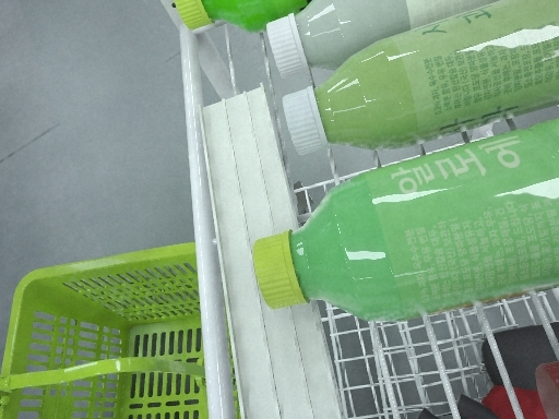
Is it more than 0.9 m from the camera to the green basket near column 67, row 304?
Answer:
No
So is the pale green bottle near column 388, row 105 further from the camera than 0.3 m, would you say?
Answer:
No
Identify whichever of the light green bottle near column 417, row 260 and the point at column 128, row 225 lies farther from the camera.
Answer:
The point at column 128, row 225, I'd say.
What's the straight distance from the point at column 107, row 76 over to the green basket near column 67, row 304 in m? No need to be exact.
Answer:
About 0.54 m apart.
Find the distance between the point at column 479, row 380 and the camera. Measure in m. No need to be exact.
Answer:
Depth: 0.50 m.
what is distance between the pale green bottle near column 388, row 105 and the light green bottle near column 417, row 260
Measure in m. No need to be exact.
Answer:
roughly 0.08 m
distance camera the point at column 107, row 76
Measure in m. No need to be exact.
Answer:
Depth: 0.91 m.
In terms of distance from the camera, does the point at column 13, row 96 exceed the point at column 518, row 283?
Answer:
Yes
